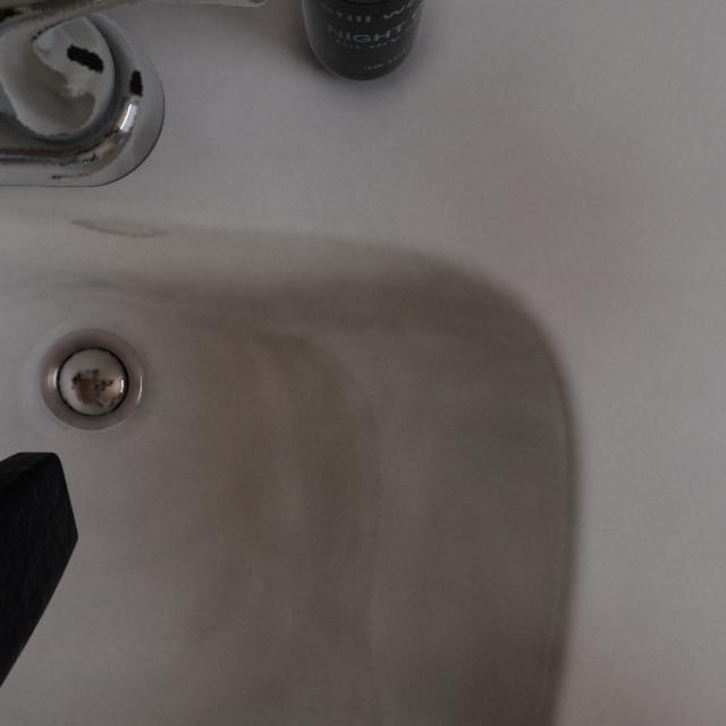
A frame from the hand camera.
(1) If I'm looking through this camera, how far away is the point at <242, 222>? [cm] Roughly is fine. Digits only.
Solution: 23
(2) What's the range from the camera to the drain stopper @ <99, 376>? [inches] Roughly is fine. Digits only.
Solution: 14
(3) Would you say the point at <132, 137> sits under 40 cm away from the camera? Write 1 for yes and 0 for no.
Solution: 1
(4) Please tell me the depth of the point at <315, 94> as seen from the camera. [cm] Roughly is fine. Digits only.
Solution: 22
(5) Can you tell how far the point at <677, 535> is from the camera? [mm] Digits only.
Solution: 233
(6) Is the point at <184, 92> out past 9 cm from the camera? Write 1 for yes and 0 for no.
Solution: 1
